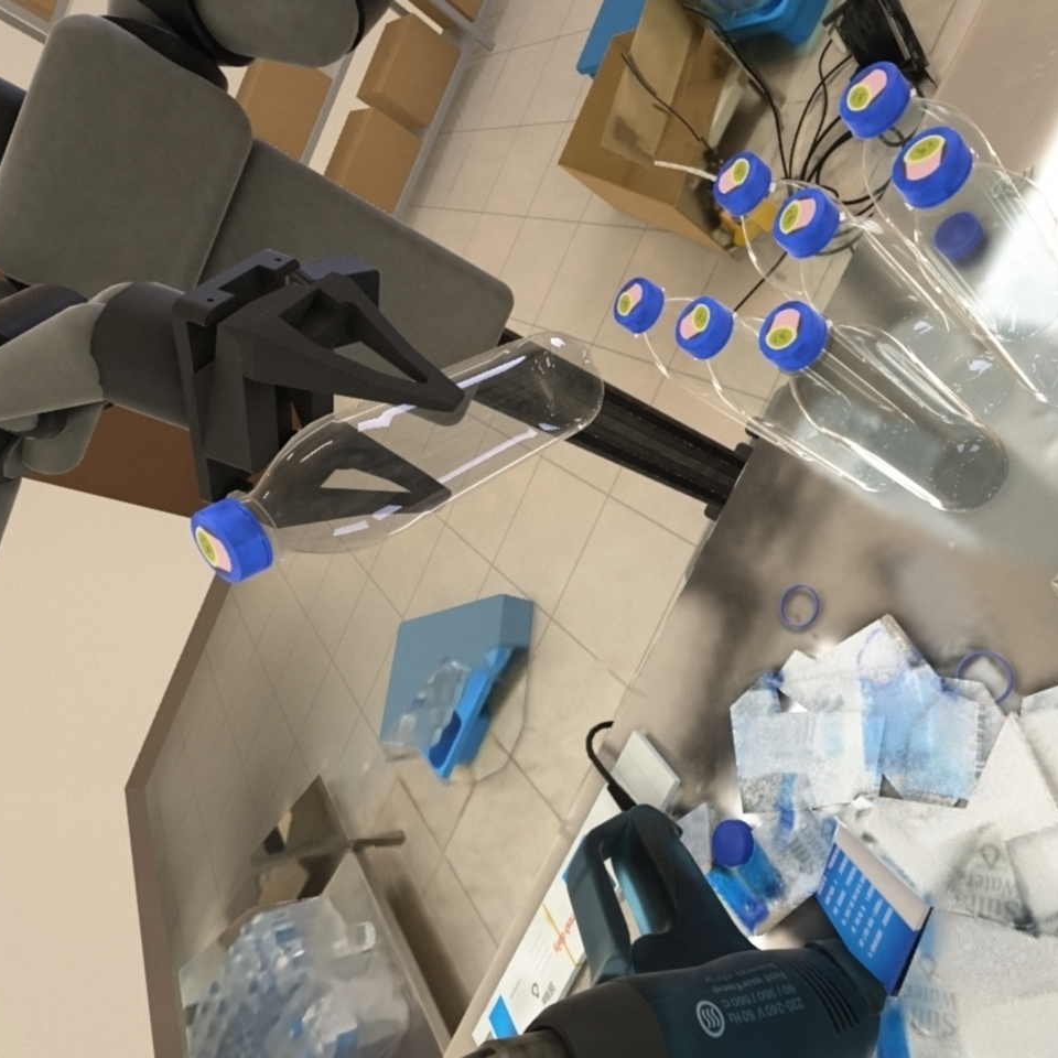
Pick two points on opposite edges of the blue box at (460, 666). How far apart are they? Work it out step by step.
Physical size: about 50.5 cm
Edges: (442, 778), (472, 601)
Size in the image = sqrt((472 - 442)^2 + (778 - 601)^2) = 180 px
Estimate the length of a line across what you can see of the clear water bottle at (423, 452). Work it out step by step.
Physical size: about 4.8 cm
Edges: (396, 404), (452, 503)
Size in the image = sqrt((452 - 396)^2 + (503 - 404)^2) = 114 px
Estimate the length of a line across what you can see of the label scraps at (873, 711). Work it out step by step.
Physical size: about 17.8 cm
Edges: (731, 717), (999, 707)
Size in the image = sqrt((999 - 731)^2 + (717 - 707)^2) = 268 px
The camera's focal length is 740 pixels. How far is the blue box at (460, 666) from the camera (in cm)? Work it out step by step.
Depth = focal length * physical size / size in the image = 740 * 50.5 / 180 = 207.6 cm
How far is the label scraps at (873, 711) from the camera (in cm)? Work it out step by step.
Depth = focal length * physical size / size in the image = 740 * 17.8 / 268 = 49.1 cm
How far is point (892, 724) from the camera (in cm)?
44.7
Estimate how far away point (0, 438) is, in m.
0.351
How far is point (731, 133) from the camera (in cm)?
187.0
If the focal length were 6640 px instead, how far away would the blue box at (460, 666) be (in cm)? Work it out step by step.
Depth = focal length * physical size / size in the image = 6640 * 50.5 / 180 = 1862.9 cm
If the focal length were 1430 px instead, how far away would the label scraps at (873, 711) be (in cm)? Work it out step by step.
Depth = focal length * physical size / size in the image = 1430 * 17.8 / 268 = 95.0 cm
